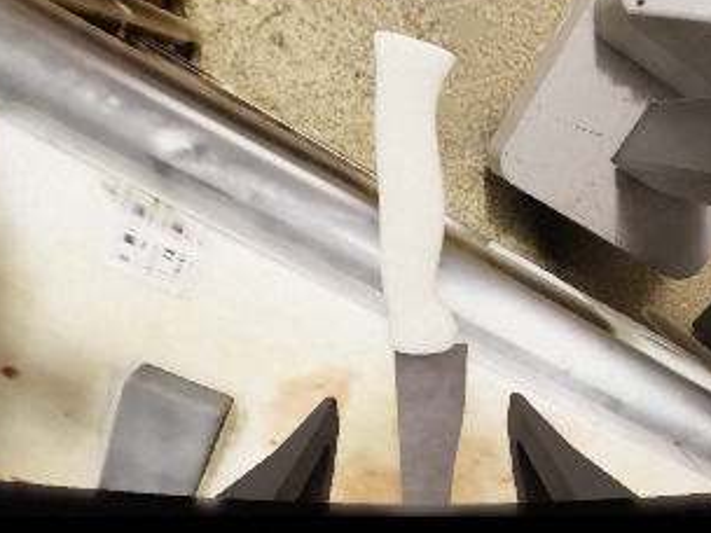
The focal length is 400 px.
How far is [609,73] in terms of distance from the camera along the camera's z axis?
669 mm

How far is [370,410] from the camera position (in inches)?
8.44

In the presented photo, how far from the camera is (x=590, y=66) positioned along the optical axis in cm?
67.2

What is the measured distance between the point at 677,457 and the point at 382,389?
179mm

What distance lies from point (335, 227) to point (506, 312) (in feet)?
0.327

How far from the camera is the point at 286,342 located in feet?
0.683

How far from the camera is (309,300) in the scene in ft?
0.651

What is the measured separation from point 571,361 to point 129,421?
0.235 metres

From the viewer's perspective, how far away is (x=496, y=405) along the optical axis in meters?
0.201

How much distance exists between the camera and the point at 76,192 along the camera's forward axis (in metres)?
0.199

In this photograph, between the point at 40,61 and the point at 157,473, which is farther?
the point at 157,473

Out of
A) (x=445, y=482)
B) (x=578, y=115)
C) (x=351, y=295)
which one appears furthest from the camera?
(x=578, y=115)

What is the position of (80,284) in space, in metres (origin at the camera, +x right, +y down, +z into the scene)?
(-0.124, 0.011, 0.215)

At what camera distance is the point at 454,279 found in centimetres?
20.4

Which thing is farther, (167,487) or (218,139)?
(167,487)

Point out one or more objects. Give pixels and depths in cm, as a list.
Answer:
- grey sharpening stone (169, 435): 21.8 cm
- long knife (398, 59): 14.5 cm

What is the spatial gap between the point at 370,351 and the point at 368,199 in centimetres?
7.6

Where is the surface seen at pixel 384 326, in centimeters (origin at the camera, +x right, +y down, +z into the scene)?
(1.7, 3.1, 19.7)
